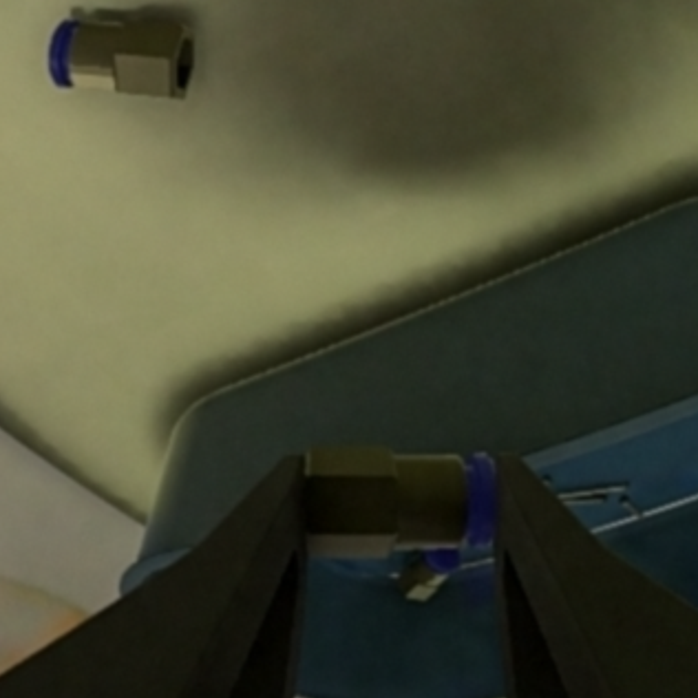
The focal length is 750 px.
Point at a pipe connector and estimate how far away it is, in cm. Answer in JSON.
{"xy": [429, 493], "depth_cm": 10.8}
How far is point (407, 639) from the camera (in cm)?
29.2
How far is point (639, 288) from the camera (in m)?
0.164
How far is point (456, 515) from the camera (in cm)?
10.8
